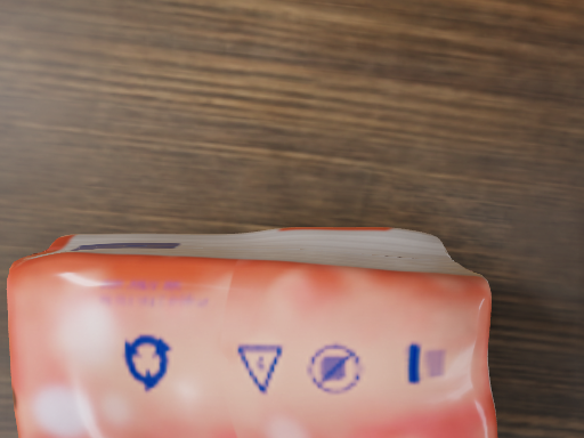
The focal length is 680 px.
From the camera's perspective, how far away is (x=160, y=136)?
5.02 inches

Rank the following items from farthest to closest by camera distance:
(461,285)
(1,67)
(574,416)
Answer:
(574,416), (1,67), (461,285)

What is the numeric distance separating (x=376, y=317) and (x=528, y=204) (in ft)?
0.253

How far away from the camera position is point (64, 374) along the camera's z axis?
0.073 m

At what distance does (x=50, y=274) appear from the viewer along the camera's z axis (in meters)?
0.073

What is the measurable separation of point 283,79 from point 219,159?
1.9 centimetres

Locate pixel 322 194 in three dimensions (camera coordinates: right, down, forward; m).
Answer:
(0.006, -0.005, 0.132)

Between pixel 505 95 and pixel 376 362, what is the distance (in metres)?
0.079

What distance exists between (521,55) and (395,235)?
0.061m

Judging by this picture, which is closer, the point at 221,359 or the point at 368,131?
the point at 221,359

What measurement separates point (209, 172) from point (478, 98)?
54 mm

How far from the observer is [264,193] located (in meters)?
0.131

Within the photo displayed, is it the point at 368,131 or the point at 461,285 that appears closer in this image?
the point at 461,285

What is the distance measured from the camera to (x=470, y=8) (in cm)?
12.9

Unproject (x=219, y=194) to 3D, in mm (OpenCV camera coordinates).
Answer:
(-14, -5, 130)

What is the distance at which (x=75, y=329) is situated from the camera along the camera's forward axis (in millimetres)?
73

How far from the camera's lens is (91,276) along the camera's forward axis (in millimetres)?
72

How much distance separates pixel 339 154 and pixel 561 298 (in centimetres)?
5.6

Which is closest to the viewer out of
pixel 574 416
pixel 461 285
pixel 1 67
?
pixel 461 285

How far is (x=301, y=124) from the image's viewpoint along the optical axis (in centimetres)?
13.0

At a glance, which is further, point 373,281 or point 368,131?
point 368,131

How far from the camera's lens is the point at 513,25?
0.131m

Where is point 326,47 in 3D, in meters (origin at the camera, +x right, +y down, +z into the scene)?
(0.007, -0.032, 0.128)
